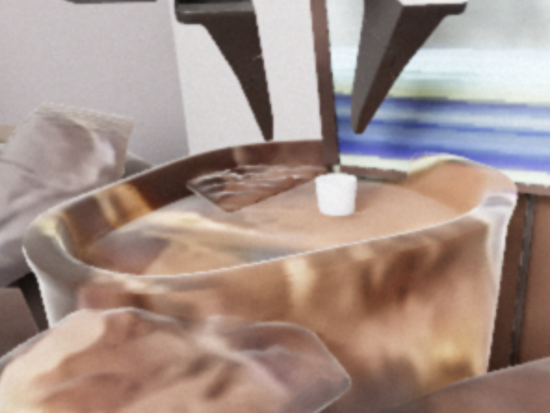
(1) Is the spot at pixel 119,276 farther from the camera than the small white hollow cylinder at 342,199, or is it the other way around?
Solution: Between the spot at pixel 119,276 and the small white hollow cylinder at 342,199, the one lying at greater depth is the small white hollow cylinder at 342,199.
(2) What depth would a depth sensor at the camera report for the spot at pixel 435,369? Report lengths in inches.
Solution: The distance between the lens and the spot at pixel 435,369 is 7.3 in.
(3) Estimate the camera's range to the spot at pixel 266,125. Report lengths in inches.
Solution: The estimated depth of the spot at pixel 266,125 from the camera is 9.6 in.
(4) What's the depth of the spot at pixel 383,359 in this frame? Report lengths in inches.
Solution: The photo places the spot at pixel 383,359 at a depth of 6.8 in.
(5) depth from camera for the spot at pixel 144,300
Report lengths in inches.
Solution: Along the camera's viewing axis, the spot at pixel 144,300 is 6.4 in out.
(6) Compute the depth of the spot at pixel 465,412 in camera coordinates. Report lengths in inches.
Solution: Along the camera's viewing axis, the spot at pixel 465,412 is 6.6 in out.
(7) how far away is the spot at pixel 404,26 from the camera in this shot
Report lengths in inches.
Solution: From the viewpoint of this photo, the spot at pixel 404,26 is 8.1 in away.
